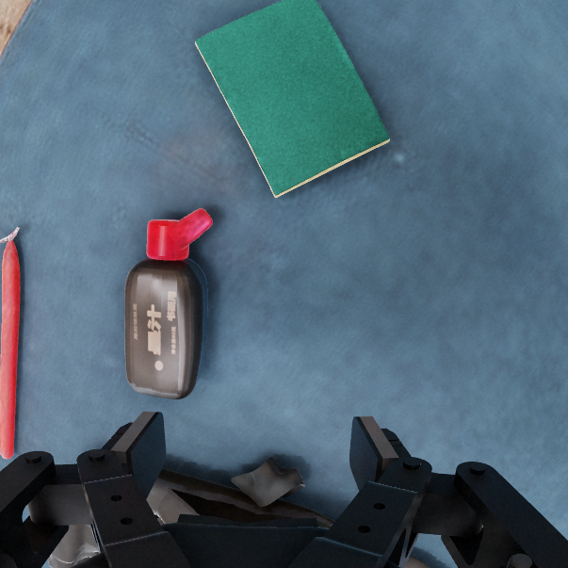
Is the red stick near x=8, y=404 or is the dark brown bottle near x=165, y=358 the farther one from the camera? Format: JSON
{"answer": "red stick"}
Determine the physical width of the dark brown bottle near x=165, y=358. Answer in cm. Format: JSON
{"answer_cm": 4.9}
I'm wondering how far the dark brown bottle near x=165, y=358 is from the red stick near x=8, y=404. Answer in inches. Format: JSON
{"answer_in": 6.5}
